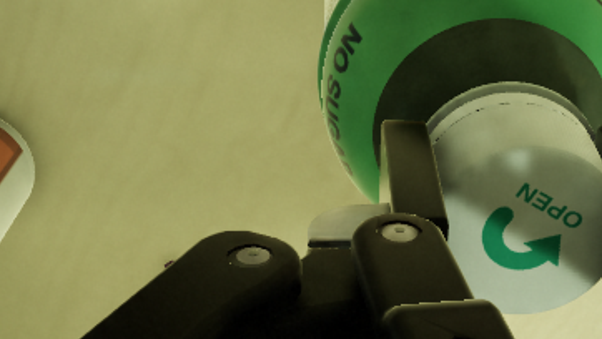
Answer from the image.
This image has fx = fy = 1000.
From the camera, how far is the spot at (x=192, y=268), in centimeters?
11.7 cm
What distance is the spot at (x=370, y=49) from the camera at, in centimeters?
18.6 cm
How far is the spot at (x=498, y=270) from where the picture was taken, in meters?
0.154 m
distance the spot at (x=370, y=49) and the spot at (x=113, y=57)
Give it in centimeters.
23.0 cm
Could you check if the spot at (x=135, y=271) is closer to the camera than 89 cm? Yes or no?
Yes
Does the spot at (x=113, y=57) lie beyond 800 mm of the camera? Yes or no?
No
